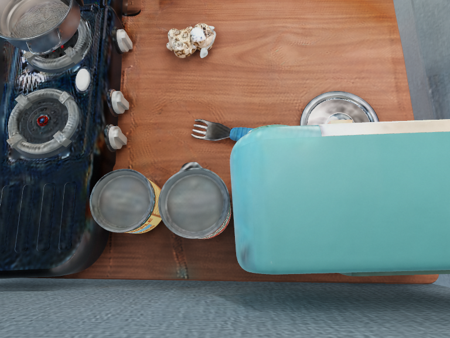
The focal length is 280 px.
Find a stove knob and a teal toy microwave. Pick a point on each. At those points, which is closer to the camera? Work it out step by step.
Stove knob: at (115, 142), depth ≈ 33.9 cm
Teal toy microwave: at (374, 190), depth ≈ 18.3 cm
Depths: 18.3 < 33.9
Closer to the camera: teal toy microwave
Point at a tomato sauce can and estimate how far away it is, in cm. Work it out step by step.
Location: (195, 189)
Edge pixels: (170, 230), (221, 178)
Apparent size = √((221 − 170)² + (230 − 178)²) = 73 px
Actual size ≈ 6.6 cm
Depth = focal length × actual size / apparent size = 280 × 6.6 / 73 = 25.3 cm
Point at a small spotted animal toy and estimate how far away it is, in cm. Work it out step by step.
Location: (205, 39)
Edge pixels: (168, 40), (214, 40)
Apparent size = 214 − 168 = 46 px
Actual size ≈ 6.1 cm
Depth = focal length × actual size / apparent size = 280 × 6.1 / 46 = 37.1 cm
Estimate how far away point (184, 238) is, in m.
0.333
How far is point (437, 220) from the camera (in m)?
0.177
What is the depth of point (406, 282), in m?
0.310
